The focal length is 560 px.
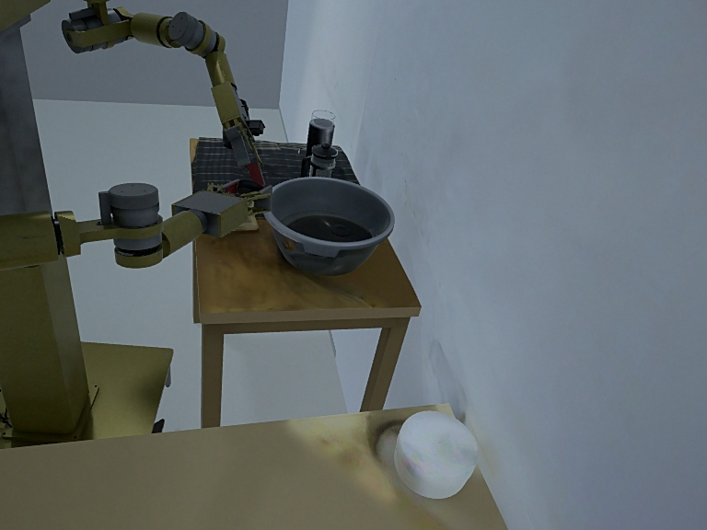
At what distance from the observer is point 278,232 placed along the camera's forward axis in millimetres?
1264

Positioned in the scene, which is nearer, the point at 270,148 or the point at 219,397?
the point at 219,397

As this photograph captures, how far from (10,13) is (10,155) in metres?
0.226

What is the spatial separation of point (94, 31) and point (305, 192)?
597 mm

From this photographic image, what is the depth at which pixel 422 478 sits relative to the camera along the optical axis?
87.4 centimetres

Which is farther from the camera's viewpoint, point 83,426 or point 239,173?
point 239,173

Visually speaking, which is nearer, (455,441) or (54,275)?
(455,441)

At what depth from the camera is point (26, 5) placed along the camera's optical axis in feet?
2.950

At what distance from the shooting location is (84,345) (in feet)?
5.272

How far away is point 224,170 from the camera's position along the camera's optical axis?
1638 mm

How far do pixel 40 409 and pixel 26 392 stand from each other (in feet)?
0.209

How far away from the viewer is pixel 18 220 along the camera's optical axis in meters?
0.670

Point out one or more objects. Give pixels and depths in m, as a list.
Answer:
- glass carafe (318, 166): 1.522 m
- white round container (426, 449): 0.898 m
- grey plastic basin (318, 197): 1.454 m

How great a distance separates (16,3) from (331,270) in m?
0.757

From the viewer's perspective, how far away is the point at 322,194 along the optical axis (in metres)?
1.454

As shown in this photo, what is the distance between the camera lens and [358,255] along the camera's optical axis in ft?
4.156

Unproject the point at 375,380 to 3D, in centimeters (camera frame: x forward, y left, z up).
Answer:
(146.8, -5.7, -30.3)

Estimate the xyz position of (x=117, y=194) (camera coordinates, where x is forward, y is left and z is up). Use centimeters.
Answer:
(72.0, 30.4, 9.1)
